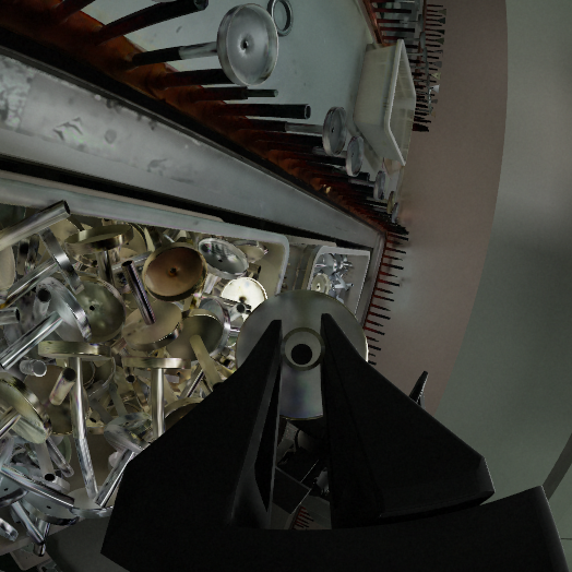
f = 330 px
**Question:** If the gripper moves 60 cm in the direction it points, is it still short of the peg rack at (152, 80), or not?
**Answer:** no

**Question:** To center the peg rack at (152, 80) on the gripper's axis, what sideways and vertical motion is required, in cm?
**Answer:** left: 16.4 cm; up: 8.6 cm

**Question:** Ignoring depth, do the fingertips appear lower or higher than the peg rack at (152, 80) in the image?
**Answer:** lower

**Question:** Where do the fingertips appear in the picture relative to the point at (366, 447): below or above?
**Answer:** above

